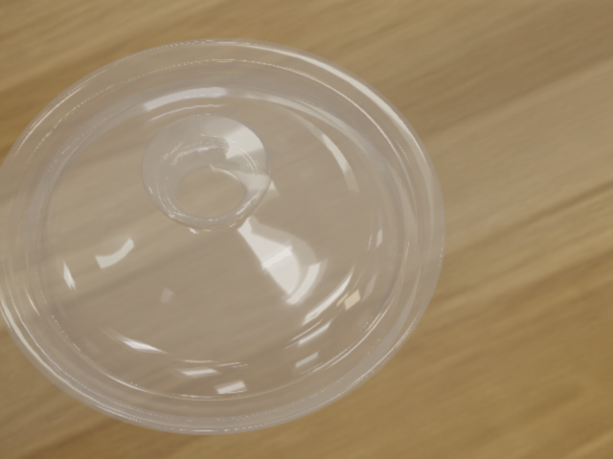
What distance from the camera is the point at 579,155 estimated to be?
0.566 m

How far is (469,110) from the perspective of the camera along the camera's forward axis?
22.57 inches

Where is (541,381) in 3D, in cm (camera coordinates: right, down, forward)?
(4.7, 3.0, 53.9)

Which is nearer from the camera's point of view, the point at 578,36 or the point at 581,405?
the point at 581,405

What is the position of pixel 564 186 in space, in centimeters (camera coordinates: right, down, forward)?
(5.4, -0.9, 56.3)

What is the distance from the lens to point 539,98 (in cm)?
57.4

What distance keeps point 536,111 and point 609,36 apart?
25 mm

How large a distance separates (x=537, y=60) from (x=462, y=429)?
0.090 m

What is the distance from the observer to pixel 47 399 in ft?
1.774

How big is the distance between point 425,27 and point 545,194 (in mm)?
49

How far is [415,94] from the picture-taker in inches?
22.67

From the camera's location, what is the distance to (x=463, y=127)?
1.874 ft

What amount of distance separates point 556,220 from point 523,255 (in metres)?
0.011

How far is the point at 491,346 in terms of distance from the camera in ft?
1.783

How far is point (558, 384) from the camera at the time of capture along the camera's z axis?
539 mm

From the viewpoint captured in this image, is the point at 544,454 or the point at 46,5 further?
the point at 46,5

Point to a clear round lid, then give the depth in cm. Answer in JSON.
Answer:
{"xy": [137, 215], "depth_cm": 53.8}
